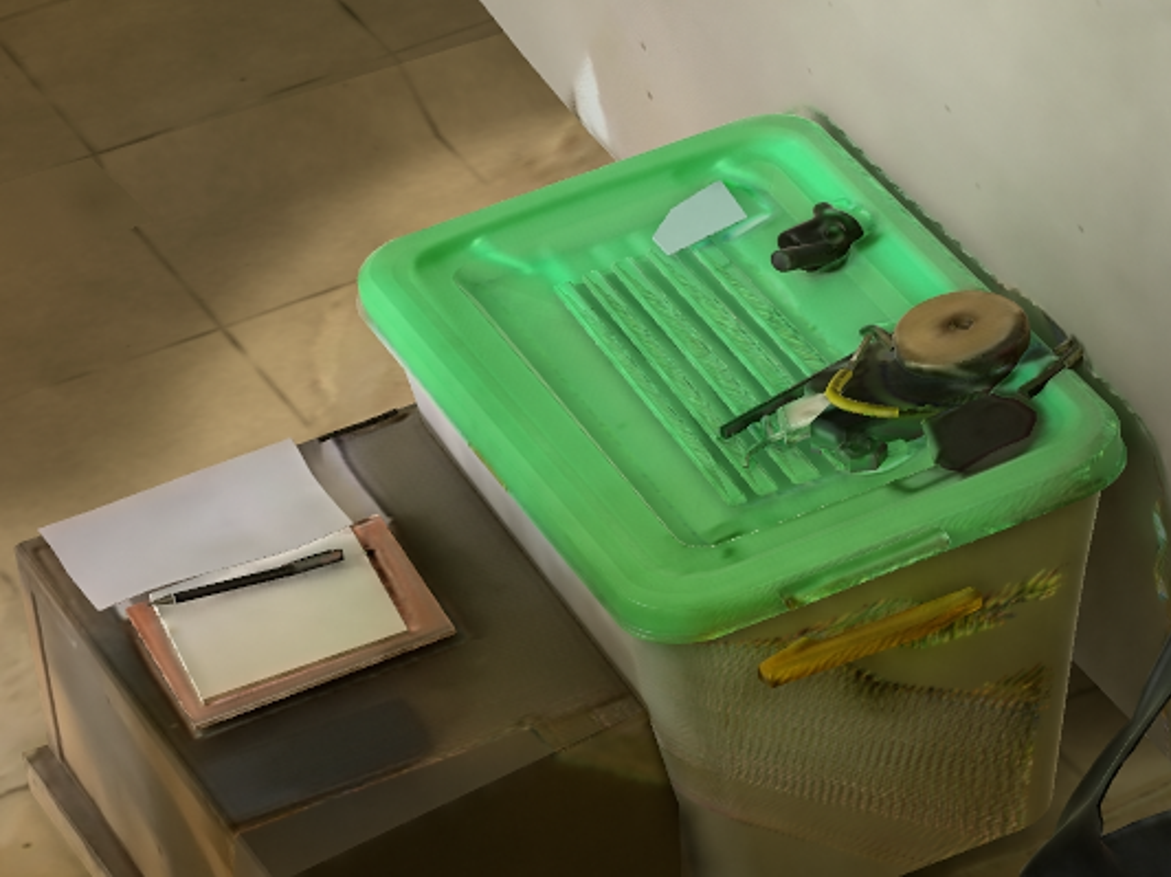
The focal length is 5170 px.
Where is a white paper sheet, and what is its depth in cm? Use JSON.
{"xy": [238, 511], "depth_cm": 382.7}
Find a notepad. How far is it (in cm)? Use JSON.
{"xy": [249, 656], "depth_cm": 366.6}
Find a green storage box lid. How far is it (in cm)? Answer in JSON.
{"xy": [611, 278], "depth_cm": 385.7}
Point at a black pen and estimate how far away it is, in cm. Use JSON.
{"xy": [275, 572], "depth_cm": 373.7}
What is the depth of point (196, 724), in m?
3.618
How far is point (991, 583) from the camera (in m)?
3.620
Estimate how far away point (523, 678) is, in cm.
364.6
